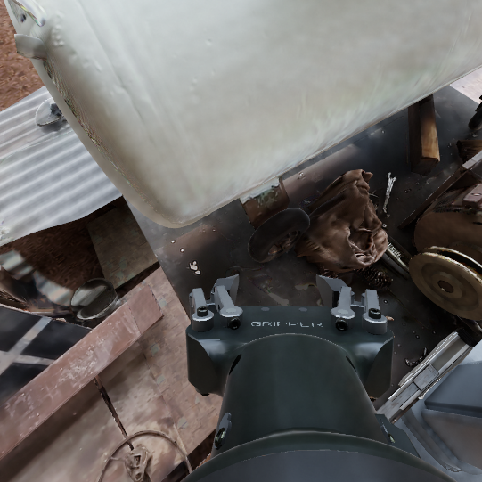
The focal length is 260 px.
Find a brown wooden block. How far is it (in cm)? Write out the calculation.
Position in the image: (417, 114)
Edge pixels: (409, 136), (437, 134)
Apparent size = √((437 - 409)² + (136 - 134)²) = 28 px
True size ≈ 5.5 cm
Depth = focal length · true size / apparent size = 260 · 5.5 / 28 = 51.1 cm
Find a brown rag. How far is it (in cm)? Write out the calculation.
Position in the image: (348, 220)
Edge pixels: (326, 188), (347, 271)
Apparent size = √((347 - 326)² + (271 - 188)²) = 86 px
True size ≈ 13.4 cm
Depth = focal length · true size / apparent size = 260 · 13.4 / 86 = 40.5 cm
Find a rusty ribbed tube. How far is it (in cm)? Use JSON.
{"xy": [385, 280], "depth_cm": 41.3}
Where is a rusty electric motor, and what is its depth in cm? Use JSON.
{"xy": [462, 257], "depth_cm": 30.9}
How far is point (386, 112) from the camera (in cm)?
34.2
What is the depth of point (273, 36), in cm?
20.4
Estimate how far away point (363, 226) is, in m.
0.40
